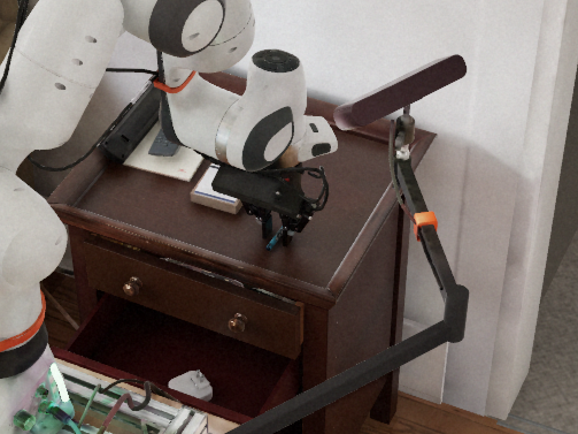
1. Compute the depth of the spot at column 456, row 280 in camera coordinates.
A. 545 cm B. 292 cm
B
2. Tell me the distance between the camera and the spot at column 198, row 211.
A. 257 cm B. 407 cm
A
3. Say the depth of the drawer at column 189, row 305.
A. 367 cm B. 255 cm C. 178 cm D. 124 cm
B
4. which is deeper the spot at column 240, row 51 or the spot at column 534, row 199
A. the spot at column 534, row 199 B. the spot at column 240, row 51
A
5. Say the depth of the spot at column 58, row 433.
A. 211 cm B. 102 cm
A
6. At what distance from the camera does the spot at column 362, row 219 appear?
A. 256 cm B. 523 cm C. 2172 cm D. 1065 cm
A
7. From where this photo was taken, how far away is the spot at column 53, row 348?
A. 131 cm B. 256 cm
B
